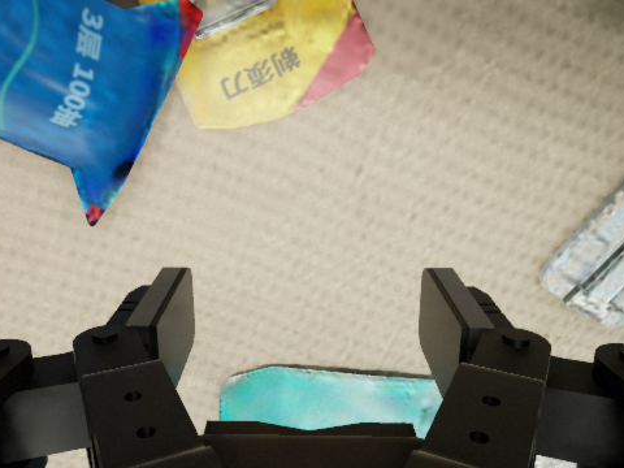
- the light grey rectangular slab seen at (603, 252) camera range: 347 mm
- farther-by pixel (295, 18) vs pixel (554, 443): 177 mm
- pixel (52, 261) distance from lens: 338 mm
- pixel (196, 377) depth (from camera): 382 mm
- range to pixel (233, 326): 366 mm
